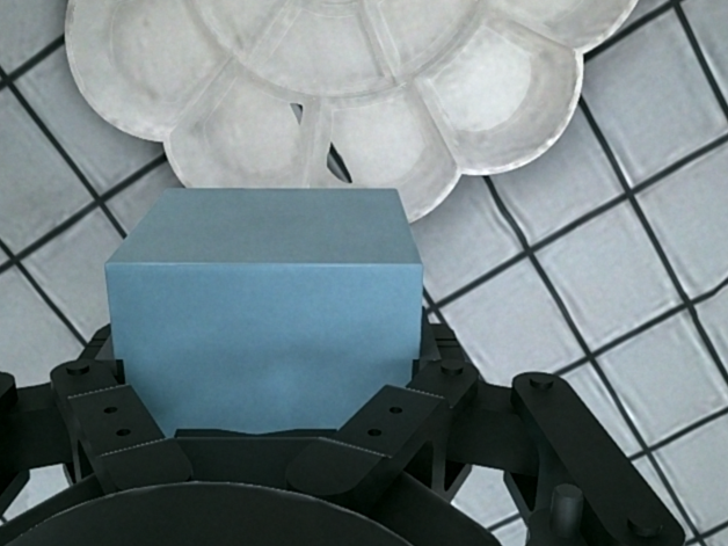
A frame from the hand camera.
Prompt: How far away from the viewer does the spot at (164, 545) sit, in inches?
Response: approx. 3 inches

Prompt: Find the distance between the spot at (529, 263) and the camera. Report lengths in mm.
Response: approx. 278 millimetres

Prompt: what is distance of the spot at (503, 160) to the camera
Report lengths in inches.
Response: approx. 10 inches

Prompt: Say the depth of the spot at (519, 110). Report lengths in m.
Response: approx. 0.26 metres

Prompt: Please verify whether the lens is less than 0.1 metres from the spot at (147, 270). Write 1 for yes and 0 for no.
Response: 0

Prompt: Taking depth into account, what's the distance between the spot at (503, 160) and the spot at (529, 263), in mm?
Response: approx. 43 millimetres

